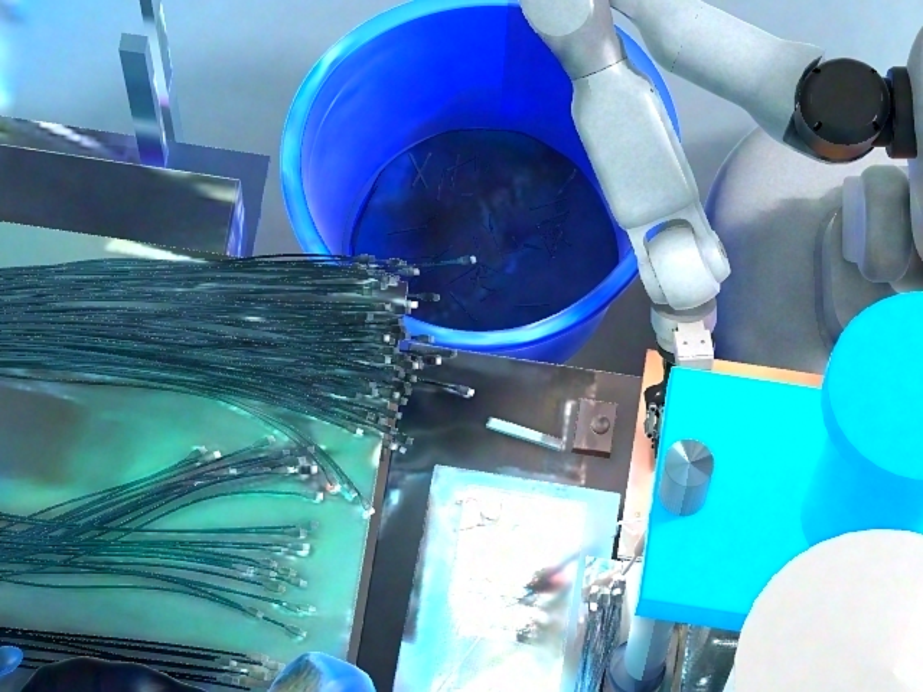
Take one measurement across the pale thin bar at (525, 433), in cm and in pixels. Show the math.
Actual span: about 9.5 cm
Opposite edges: (487, 421), (560, 445)
Span in the image = sqrt((560 - 487)^2 + (445 - 421)^2) = 77 px
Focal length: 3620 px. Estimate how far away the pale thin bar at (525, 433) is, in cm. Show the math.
Distance = focal length * actual span / span in the image = 3620 * 9.5 / 77 = 446.6 cm
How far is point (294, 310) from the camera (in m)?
4.48
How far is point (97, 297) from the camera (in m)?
4.47
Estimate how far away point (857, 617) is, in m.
3.04
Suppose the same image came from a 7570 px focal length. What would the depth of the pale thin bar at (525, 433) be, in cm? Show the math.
Distance = focal length * actual span / span in the image = 7570 * 9.5 / 77 = 934.0 cm
